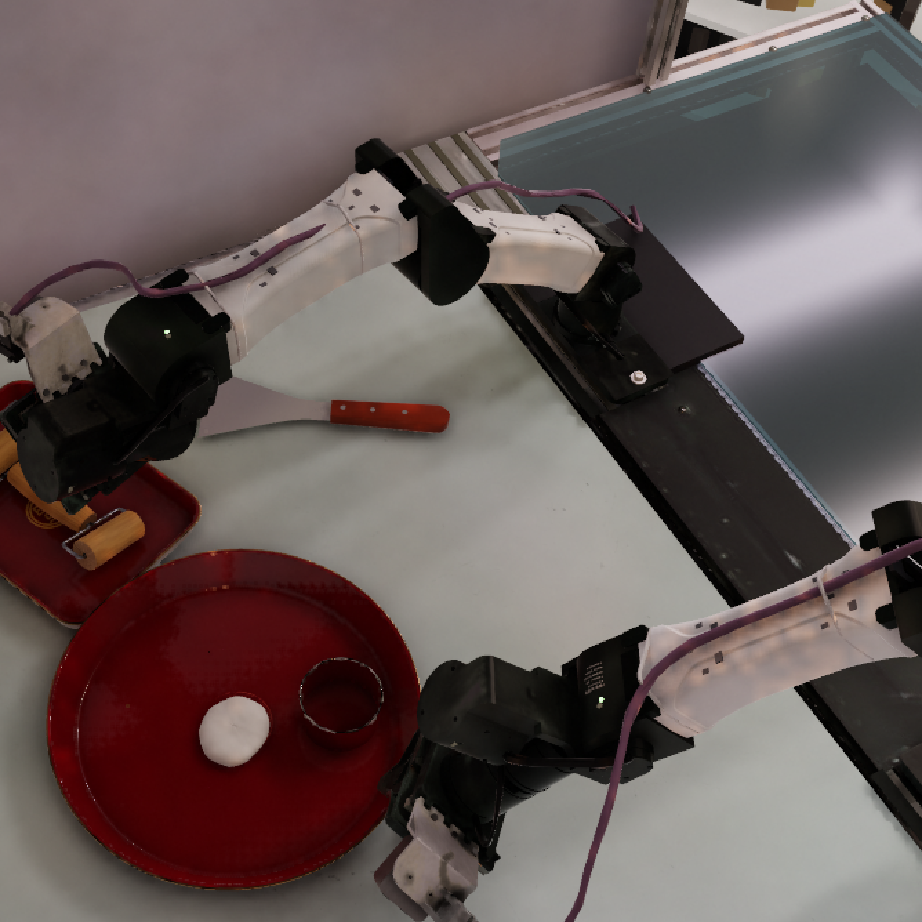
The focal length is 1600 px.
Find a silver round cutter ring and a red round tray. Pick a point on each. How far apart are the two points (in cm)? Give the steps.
Silver round cutter ring: at (369, 681), depth ≈ 131.9 cm
Red round tray: at (206, 605), depth ≈ 137.7 cm
Difference across the image ≈ 15.2 cm
Depth difference = 137.7 − 131.9 = 5.8 cm
Distance = √(difference across the image² + depth difference²) = √(15.2² + 5.8²) = 16.3 cm
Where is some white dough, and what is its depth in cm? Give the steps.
Pixel: (229, 743)
Edges: (217, 763), (249, 698)
Size in pixels = √((249 − 217)² + (763 − 698)²) = 72 px
Real size ≈ 6.0 cm
Distance from the camera = focal length × real size / size in pixels = 1600 × 6.0 / 72 = 133.3 cm
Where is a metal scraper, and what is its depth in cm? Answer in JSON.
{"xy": [258, 402], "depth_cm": 151.6}
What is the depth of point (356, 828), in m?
1.25
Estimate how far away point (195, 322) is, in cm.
112.8
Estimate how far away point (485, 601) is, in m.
1.40
